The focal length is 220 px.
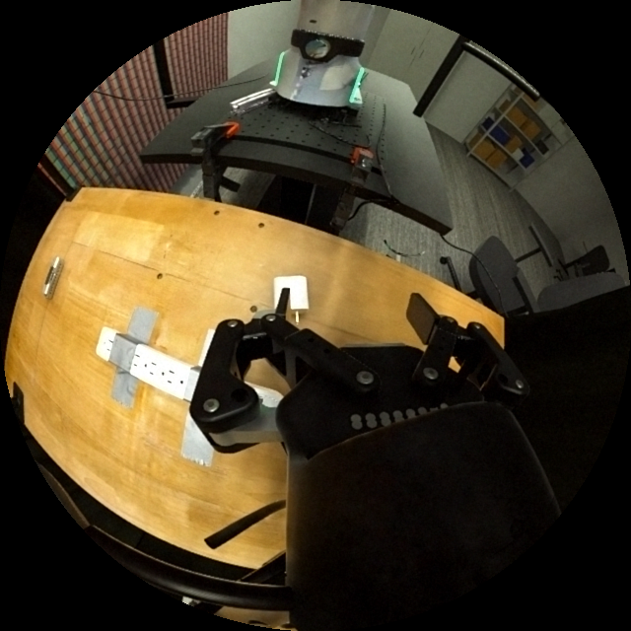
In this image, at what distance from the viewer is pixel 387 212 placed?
4.346ft

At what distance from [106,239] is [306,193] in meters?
0.50

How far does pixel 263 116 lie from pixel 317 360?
0.43 metres

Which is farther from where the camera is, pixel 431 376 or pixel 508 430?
pixel 431 376

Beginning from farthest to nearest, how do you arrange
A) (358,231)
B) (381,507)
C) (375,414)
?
(358,231) > (375,414) > (381,507)

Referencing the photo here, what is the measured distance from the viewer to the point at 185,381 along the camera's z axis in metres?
0.22

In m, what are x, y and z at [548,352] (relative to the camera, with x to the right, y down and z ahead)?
(0.488, 0.077, 0.262)

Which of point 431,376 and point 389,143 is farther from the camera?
point 389,143

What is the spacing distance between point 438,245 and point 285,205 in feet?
4.08

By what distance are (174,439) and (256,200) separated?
4.241 ft

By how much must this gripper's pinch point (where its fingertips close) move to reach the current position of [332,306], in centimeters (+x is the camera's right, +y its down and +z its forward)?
(-0.2, 0.4, 13.5)

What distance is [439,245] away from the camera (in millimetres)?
1356

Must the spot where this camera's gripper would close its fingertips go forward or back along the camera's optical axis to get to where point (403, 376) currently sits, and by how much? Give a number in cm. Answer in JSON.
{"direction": "back", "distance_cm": 8.7}

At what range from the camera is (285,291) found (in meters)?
0.14

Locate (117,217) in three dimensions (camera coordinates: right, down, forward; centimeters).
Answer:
(-37.9, -18.8, 26.4)

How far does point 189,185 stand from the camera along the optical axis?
102.1 centimetres

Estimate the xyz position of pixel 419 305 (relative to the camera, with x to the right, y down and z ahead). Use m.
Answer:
(0.071, -0.007, 0.137)

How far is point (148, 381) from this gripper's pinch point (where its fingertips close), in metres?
0.26

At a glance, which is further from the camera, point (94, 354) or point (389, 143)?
point (389, 143)

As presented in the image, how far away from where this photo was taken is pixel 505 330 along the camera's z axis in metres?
0.40

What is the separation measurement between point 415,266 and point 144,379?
140.9cm

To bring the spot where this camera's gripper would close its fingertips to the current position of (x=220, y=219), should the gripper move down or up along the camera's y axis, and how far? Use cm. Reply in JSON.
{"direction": "up", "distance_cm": 13.5}

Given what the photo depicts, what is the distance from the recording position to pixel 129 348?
207 mm

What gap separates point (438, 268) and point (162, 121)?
1777 mm

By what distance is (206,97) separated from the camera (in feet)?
0.95

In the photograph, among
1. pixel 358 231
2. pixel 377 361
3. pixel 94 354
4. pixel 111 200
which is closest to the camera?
pixel 377 361

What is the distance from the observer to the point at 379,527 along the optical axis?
21mm
